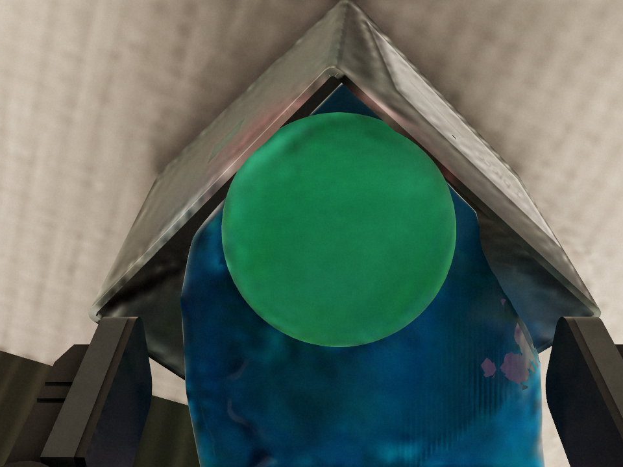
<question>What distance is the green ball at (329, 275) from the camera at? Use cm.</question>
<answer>16.5 cm.</answer>
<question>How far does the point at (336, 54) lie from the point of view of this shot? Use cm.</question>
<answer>18.2 cm.</answer>
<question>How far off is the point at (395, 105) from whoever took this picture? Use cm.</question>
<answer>19.3 cm.</answer>
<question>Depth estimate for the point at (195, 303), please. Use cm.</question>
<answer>20.9 cm.</answer>
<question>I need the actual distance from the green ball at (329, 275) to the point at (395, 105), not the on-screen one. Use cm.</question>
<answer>5.5 cm.</answer>
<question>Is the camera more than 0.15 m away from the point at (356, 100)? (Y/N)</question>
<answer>Y.</answer>
